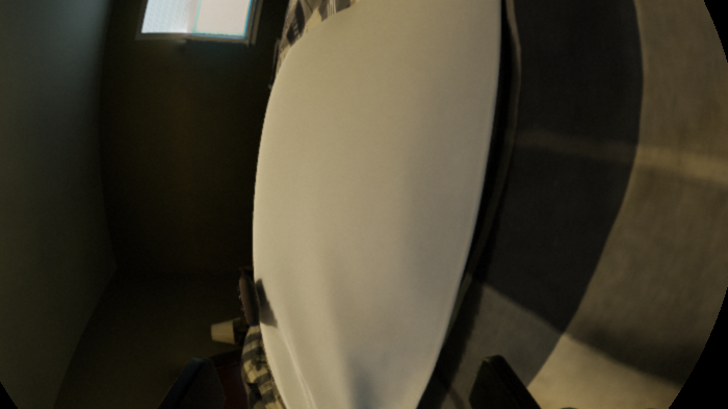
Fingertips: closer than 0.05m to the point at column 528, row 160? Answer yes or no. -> No.
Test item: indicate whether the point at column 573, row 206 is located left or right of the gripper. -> Right.
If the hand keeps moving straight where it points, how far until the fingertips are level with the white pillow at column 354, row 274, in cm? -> About 6.9cm.
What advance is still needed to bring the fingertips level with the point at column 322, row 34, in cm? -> About 13.9cm.
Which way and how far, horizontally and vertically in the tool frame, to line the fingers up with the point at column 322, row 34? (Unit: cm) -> 1.7cm left / 16.2cm up.
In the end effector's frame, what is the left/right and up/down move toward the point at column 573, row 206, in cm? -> 9.0cm right / 4.9cm up.
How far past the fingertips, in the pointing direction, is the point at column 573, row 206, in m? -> About 0.012m.
